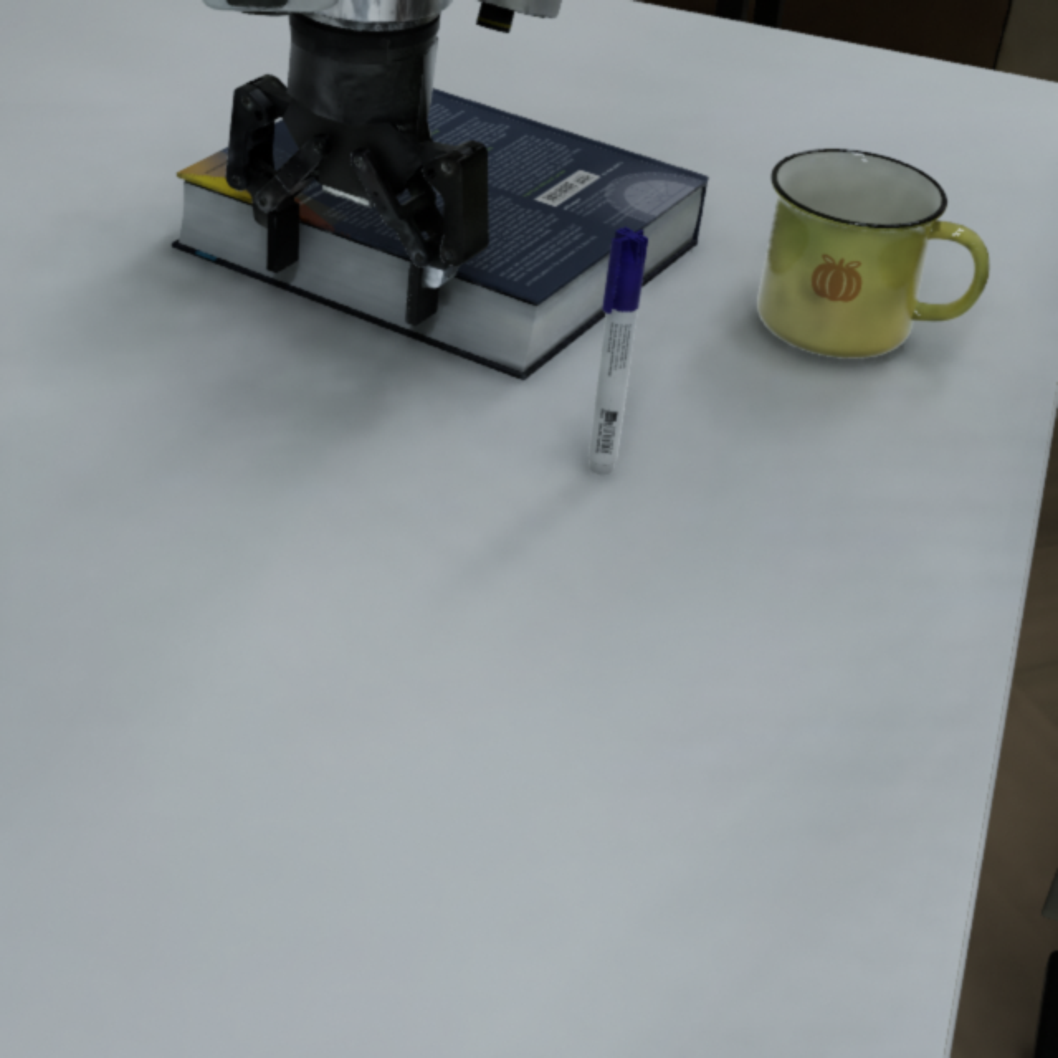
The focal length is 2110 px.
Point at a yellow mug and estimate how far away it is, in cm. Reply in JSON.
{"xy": [868, 266], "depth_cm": 113.3}
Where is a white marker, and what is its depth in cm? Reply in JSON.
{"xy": [614, 333], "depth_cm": 100.3}
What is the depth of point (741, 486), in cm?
105.4
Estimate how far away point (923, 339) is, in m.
1.199
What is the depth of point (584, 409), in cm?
110.2
